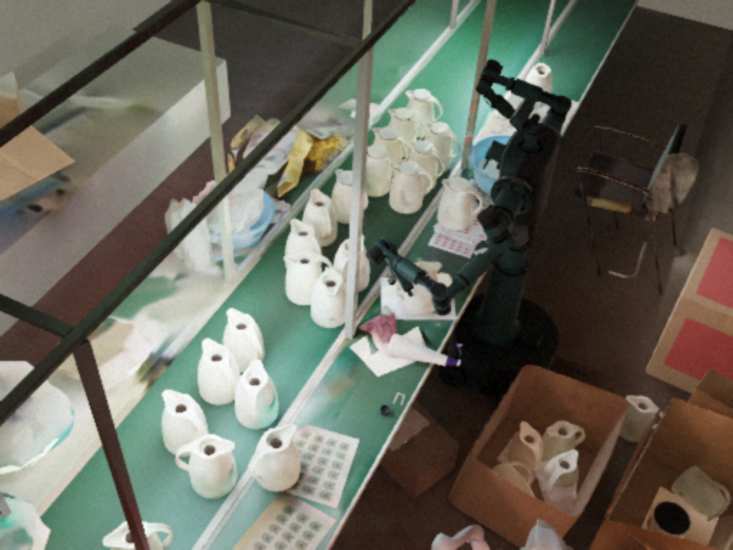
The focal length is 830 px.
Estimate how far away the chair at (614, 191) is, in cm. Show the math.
Physical span ≈ 52.6 cm
Endpoints: (578, 181), (676, 209)
Span in the image = √((676 - 578)² + (209 - 181)²) = 102 px
Distance = focal length × physical span / span in the image = 830 × 52.6 / 102 = 428.0 cm
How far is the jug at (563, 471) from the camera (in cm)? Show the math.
Physical span ≈ 14.3 cm
Endpoints: (544, 471), (578, 471)
Span in the image = 578 - 544 = 34 px
Distance = focal length × physical span / span in the image = 830 × 14.3 / 34 = 349.1 cm
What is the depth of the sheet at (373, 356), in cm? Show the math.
Physical span ≈ 20.4 cm
Endpoints: (351, 345), (397, 369)
Span in the image = √((397 - 351)² + (369 - 345)²) = 52 px
Distance = focal length × physical span / span in the image = 830 × 20.4 / 52 = 325.6 cm
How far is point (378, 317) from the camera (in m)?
3.27
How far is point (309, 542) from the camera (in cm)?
261.0
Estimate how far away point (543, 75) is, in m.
4.24
